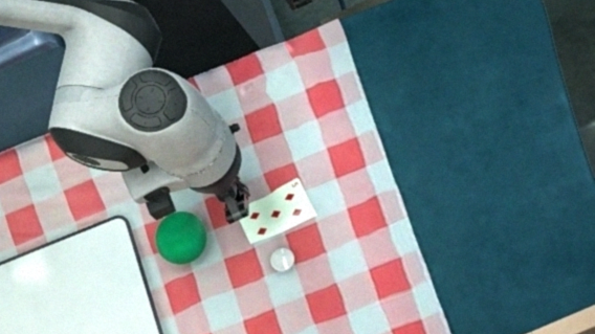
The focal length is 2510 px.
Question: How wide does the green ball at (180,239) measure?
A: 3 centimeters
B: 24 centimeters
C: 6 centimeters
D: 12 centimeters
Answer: C

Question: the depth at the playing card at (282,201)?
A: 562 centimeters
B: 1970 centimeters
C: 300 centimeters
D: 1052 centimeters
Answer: C

